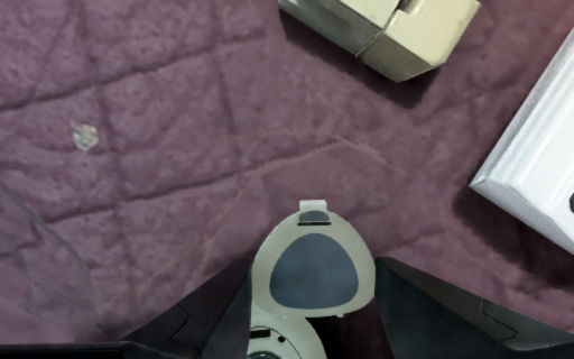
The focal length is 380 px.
From the viewpoint of this photo, the white rounded casing located at (335, 274) is 11 cm away.
Depth-wise, of the point at (90, 9) and the point at (204, 287), the nearer is the point at (204, 287).
The camera is separated from the point at (443, 45) by 13 cm.
